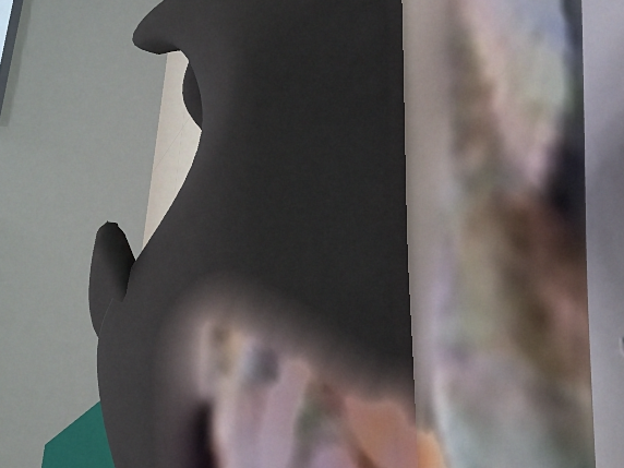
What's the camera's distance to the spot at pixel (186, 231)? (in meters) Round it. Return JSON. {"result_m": 0.19}
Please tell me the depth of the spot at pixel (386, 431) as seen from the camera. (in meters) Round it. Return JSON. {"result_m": 0.17}
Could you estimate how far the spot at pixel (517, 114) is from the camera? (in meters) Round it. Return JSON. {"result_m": 0.19}
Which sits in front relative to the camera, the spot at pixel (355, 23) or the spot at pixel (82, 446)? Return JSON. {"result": "spot at pixel (355, 23)"}
